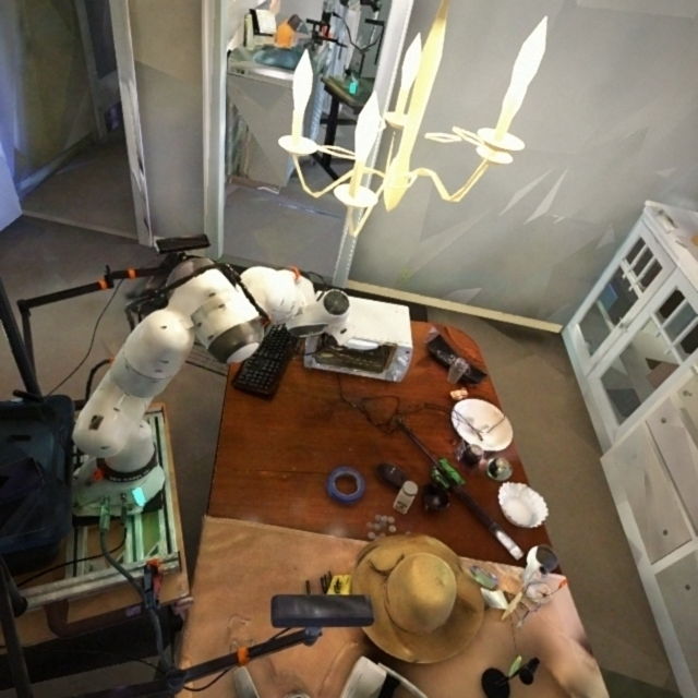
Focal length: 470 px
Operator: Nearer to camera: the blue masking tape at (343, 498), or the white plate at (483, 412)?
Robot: The blue masking tape
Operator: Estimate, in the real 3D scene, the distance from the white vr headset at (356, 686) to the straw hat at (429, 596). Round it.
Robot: 24 cm
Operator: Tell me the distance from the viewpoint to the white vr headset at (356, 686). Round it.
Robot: 99 cm
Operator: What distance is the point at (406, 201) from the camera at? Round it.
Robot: 298 cm
